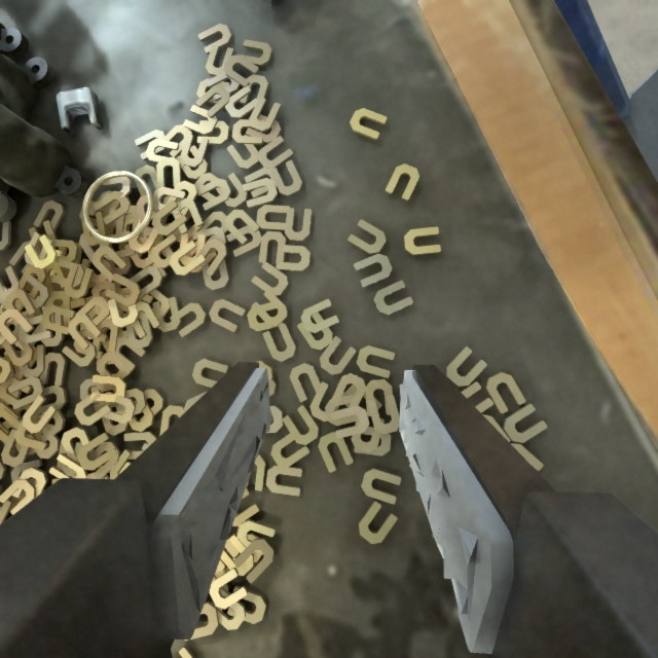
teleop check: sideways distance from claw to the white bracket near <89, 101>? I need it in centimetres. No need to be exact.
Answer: left 10 centimetres
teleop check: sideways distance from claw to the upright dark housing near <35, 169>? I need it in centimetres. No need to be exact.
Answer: left 11 centimetres
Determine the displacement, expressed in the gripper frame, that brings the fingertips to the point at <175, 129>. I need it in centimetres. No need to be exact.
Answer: left 6 centimetres, up 7 centimetres, forward 7 centimetres
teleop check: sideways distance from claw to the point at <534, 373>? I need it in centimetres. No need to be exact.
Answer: right 6 centimetres
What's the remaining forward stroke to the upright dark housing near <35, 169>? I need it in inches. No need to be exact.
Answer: approx. 2 inches
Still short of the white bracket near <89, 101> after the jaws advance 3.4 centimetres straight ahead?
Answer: yes
